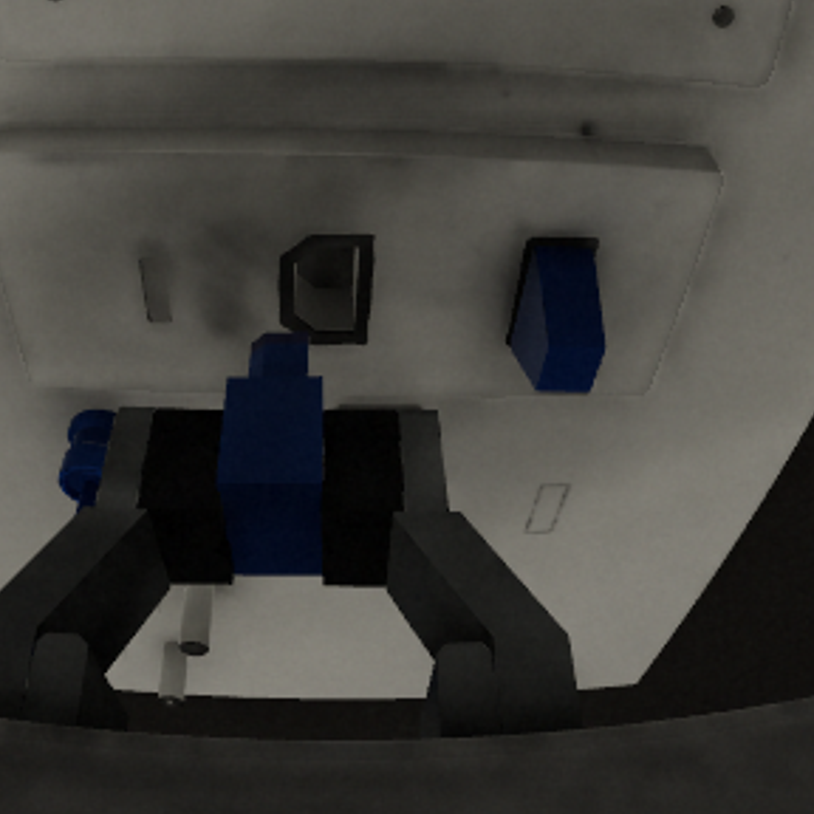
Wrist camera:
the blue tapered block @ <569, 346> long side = 2 centimetres
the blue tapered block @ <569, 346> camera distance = 12 centimetres
